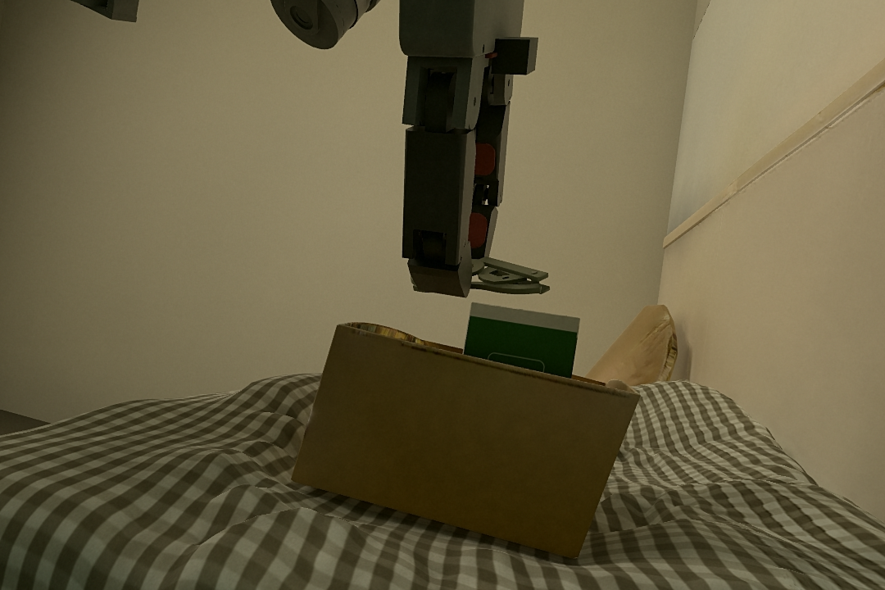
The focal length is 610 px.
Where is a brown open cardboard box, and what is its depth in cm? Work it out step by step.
Position in the image: (558, 460)
Edges: (316, 392), (610, 473)
Apparent span = sqrt((610 - 316)^2 + (473 - 392)^2) = 305 px
Real span: about 18.0 cm
Depth = focal length * real span / apparent span = 610 * 18.0 / 305 = 36.0 cm
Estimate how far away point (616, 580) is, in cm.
29.8
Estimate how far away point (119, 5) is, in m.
0.660
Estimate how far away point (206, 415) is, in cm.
48.5
